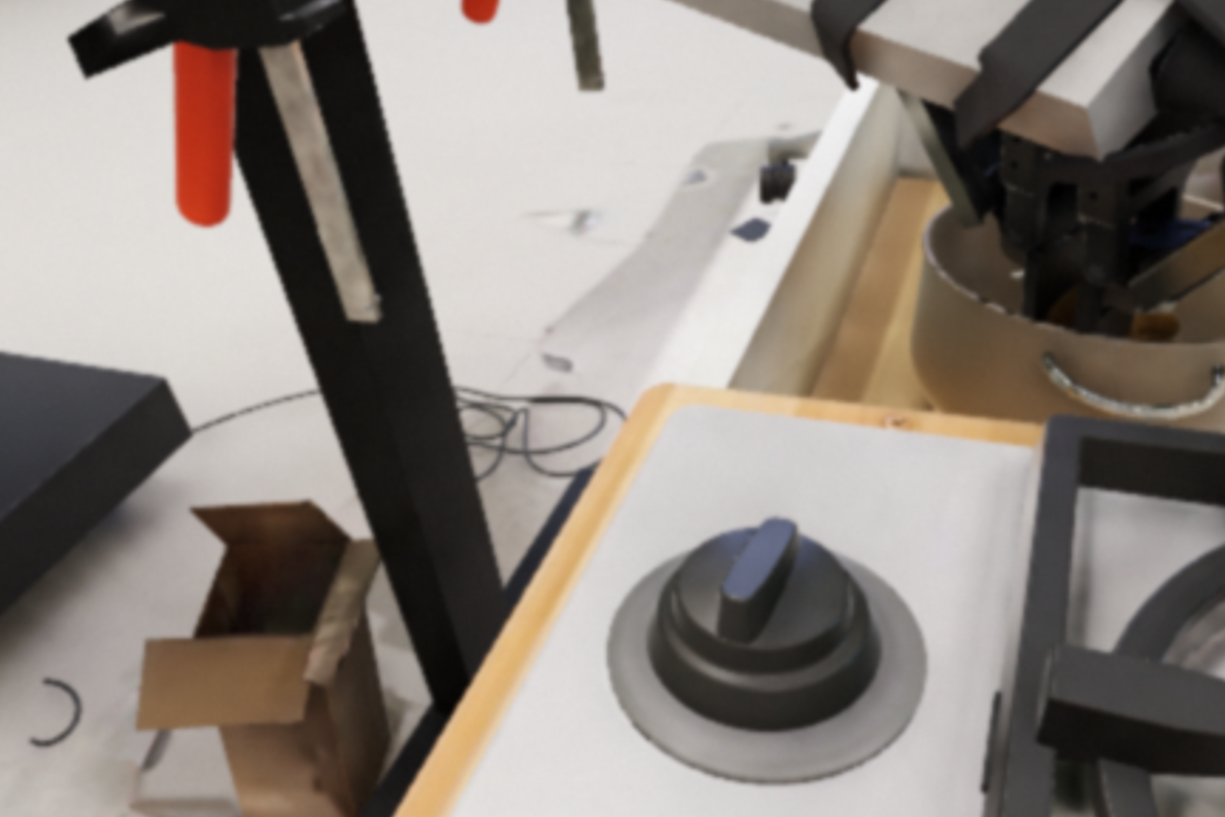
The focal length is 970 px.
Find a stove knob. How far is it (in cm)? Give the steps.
Location: (761, 625)
Opposite edges: (686, 558), (839, 711)
Size in the image = sqrt((839 - 686)^2 + (711 - 558)^2) = 216 px
Physical size: about 3.2 cm
Depth = focal length * physical size / size in the image = 970 * 3.2 / 216 = 14.4 cm
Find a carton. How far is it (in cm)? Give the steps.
Location: (282, 611)
Opposite edges: (142, 669), (376, 669)
Size in the image = 376 - 142 = 234 px
Physical size: about 19.1 cm
Depth = focal length * physical size / size in the image = 970 * 19.1 / 234 = 79.2 cm
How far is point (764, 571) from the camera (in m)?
0.14
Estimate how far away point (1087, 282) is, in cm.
30.2
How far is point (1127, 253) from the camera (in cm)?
28.3
